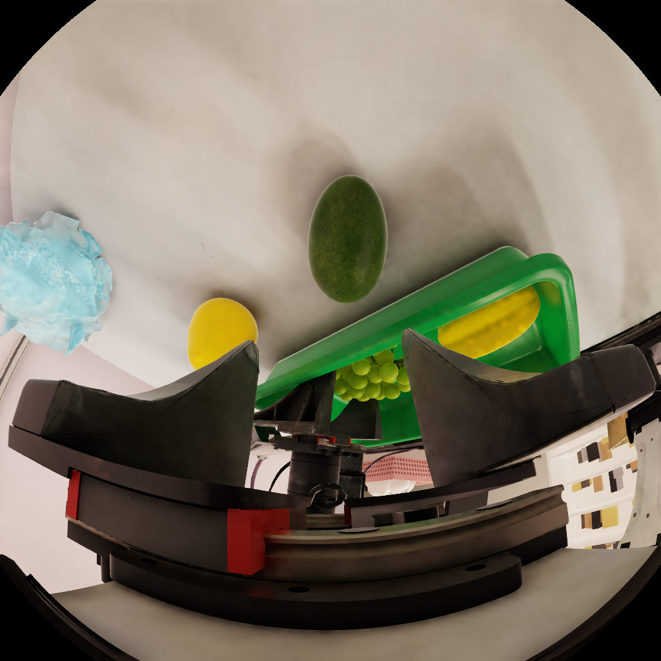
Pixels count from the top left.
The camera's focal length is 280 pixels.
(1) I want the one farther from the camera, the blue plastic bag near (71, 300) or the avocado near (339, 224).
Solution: blue plastic bag
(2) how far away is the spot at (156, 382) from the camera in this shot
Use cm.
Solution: 53.2
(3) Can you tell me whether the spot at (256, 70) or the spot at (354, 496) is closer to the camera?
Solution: spot at (256, 70)
